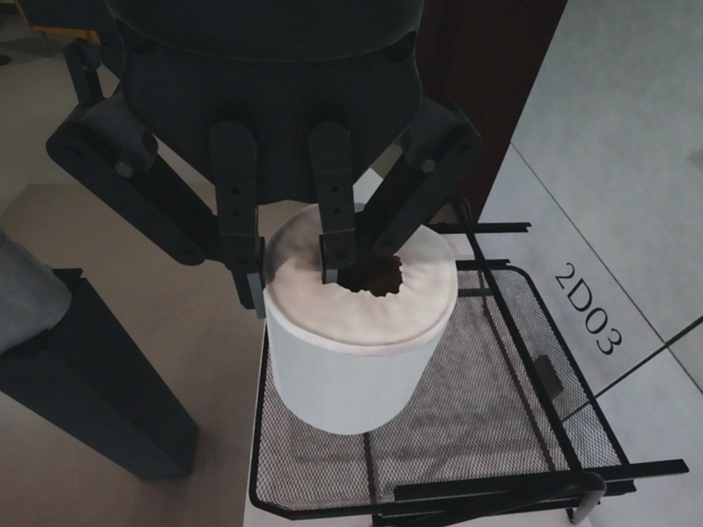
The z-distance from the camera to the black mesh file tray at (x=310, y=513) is 28.9 cm.
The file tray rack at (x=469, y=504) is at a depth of 27.7 cm.
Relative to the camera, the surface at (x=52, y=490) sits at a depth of 103.6 cm.
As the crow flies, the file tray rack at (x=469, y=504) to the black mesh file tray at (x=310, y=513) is 12.7 cm.
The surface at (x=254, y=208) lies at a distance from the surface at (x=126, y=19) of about 5.7 cm.
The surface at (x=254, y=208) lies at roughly 11.7 cm from the camera.
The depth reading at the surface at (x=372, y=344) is 14.1 cm.
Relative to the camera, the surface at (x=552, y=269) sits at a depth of 49.6 cm.
